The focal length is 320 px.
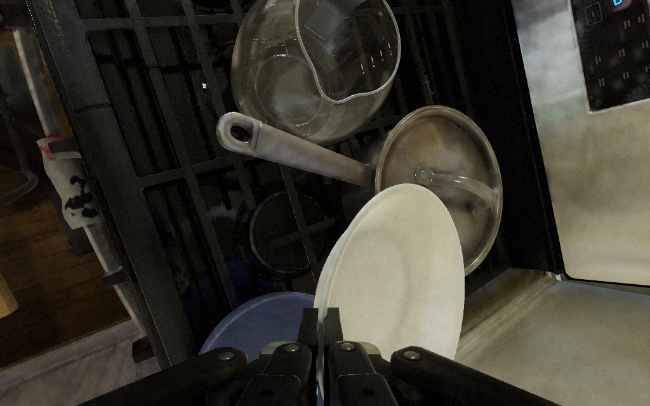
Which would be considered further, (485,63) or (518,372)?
(485,63)

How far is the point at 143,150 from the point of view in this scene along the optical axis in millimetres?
339

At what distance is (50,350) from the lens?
98.5 centimetres

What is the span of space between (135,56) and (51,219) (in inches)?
37.66

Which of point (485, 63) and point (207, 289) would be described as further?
point (485, 63)

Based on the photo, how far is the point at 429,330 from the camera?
21.7 centimetres

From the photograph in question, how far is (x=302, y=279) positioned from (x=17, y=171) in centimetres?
106.4

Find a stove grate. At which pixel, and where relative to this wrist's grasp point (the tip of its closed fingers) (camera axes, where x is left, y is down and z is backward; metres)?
[80,78], offset (0.217, -0.169, -0.143)

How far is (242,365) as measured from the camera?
89 millimetres

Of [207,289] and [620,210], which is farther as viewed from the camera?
[620,210]

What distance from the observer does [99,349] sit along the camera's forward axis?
932mm

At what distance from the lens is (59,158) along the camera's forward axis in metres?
0.367

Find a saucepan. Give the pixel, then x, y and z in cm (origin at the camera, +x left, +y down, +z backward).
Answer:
(271,147), at (4.2, -4.4, -25.1)

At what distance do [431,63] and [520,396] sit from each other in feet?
1.874

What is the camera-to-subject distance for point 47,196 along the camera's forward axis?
3.292 ft

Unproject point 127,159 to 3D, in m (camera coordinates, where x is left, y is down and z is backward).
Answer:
(0.185, -0.041, -0.300)

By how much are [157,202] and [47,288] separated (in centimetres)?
98.7

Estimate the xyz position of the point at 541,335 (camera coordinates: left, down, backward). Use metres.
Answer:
(-0.347, 0.213, -0.513)

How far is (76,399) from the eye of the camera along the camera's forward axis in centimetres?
69.7
